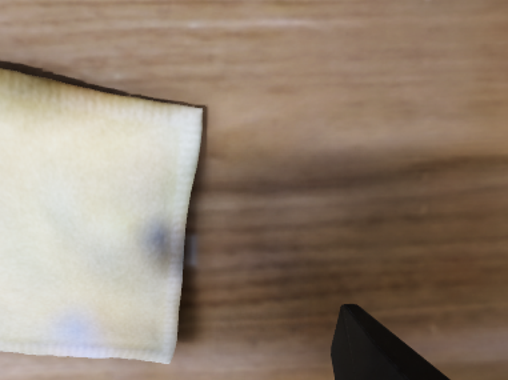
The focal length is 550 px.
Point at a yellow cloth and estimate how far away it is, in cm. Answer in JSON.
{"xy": [16, 199], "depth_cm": 16.5}
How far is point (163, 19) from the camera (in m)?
0.179
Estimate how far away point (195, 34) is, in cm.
18.0
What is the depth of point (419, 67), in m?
0.184
